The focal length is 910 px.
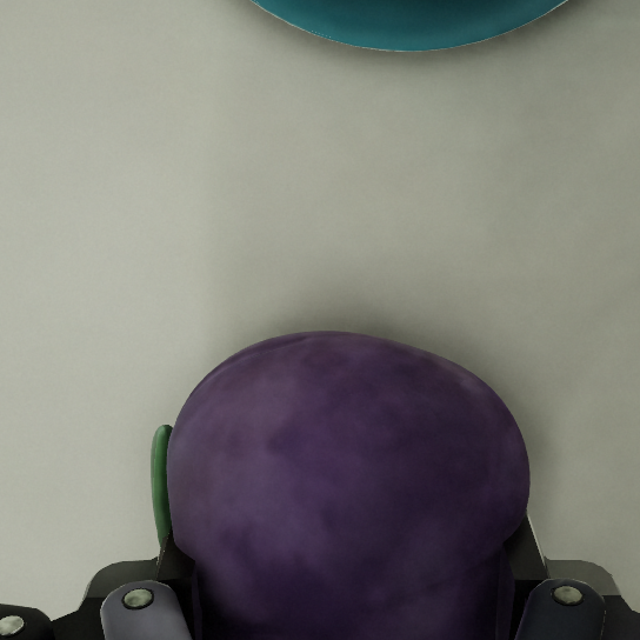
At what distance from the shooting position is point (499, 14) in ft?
0.524

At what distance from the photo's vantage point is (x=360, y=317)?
19.4cm

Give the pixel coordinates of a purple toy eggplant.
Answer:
[372, 553]

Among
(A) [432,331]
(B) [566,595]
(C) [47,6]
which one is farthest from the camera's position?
(A) [432,331]

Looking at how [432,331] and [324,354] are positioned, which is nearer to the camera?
[324,354]

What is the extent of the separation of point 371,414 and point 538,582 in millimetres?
39

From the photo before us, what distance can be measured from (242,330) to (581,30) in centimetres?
9.1

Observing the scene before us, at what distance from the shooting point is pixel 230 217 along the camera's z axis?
0.186m

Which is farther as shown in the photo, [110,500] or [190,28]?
[110,500]

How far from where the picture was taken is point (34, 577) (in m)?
0.217

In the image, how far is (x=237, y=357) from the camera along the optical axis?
160 mm

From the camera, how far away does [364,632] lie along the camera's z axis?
0.475 ft

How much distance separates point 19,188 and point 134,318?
1.37 inches

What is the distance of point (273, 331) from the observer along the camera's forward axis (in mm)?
195

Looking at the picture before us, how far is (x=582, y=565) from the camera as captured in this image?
0.507ft

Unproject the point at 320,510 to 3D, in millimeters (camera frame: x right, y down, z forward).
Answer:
(0, 30, 141)

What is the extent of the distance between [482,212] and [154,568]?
0.310ft

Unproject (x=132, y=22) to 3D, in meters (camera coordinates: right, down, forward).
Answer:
(-0.035, -0.056, 0.173)
